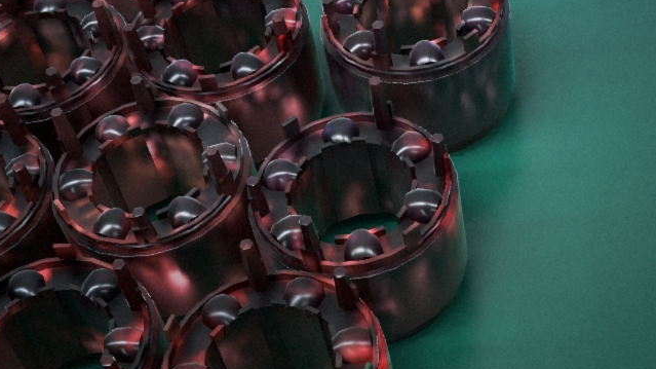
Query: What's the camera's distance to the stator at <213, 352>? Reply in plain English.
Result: Looking through the camera, the stator at <213, 352> is about 0.289 meters away.
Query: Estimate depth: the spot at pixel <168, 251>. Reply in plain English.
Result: The depth of the spot at pixel <168, 251> is 0.307 meters.
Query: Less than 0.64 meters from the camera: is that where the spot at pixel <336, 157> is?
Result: Yes
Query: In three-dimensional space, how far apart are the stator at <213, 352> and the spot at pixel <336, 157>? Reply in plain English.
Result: The straight-line distance between the stator at <213, 352> and the spot at pixel <336, 157> is 0.059 meters.
